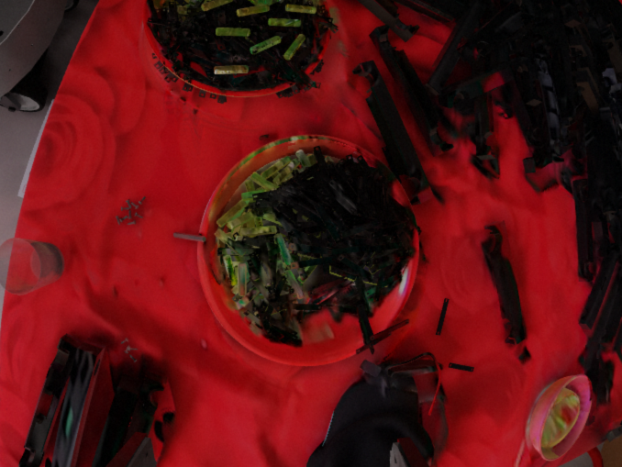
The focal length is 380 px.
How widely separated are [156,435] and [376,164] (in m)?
0.421

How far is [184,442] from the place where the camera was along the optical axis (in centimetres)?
39.6

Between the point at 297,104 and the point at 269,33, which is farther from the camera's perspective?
the point at 297,104

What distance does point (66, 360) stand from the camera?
34.5 cm

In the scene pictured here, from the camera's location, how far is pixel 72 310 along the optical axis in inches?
14.27

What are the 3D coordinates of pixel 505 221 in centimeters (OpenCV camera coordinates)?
(31.4, -1.4, 55.7)

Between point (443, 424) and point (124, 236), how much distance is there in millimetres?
516

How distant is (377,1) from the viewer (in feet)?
1.614

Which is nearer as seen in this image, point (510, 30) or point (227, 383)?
point (227, 383)

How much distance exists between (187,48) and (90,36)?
14.1cm

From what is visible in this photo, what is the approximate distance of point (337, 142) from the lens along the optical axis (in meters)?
0.426

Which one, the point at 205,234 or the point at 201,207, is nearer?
the point at 205,234

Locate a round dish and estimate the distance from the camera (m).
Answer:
[329, 249], 0.418 m

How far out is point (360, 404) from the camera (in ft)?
1.431

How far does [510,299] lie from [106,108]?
0.614 meters

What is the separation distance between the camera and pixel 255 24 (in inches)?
15.01

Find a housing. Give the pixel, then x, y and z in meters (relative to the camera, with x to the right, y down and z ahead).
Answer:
(61, 362), at (-0.272, 0.151, 0.341)

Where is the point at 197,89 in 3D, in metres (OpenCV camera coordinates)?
(-0.134, -0.170, 0.414)

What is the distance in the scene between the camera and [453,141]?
1.731 feet
